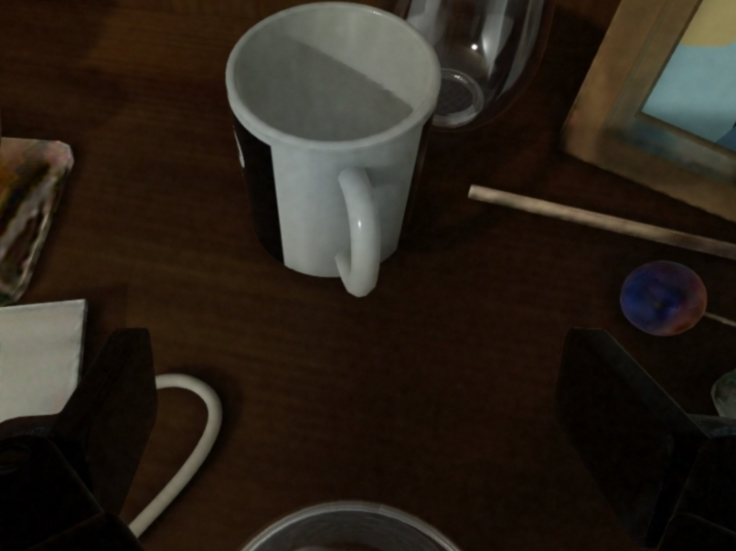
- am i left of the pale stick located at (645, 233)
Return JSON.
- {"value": true}
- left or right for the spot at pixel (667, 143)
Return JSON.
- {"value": "right"}
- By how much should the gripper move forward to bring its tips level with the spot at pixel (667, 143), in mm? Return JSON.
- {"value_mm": 168}
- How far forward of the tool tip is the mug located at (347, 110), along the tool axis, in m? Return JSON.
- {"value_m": 0.174}
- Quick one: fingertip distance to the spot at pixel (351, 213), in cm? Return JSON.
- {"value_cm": 7.3}
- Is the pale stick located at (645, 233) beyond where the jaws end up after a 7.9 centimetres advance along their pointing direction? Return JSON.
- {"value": true}
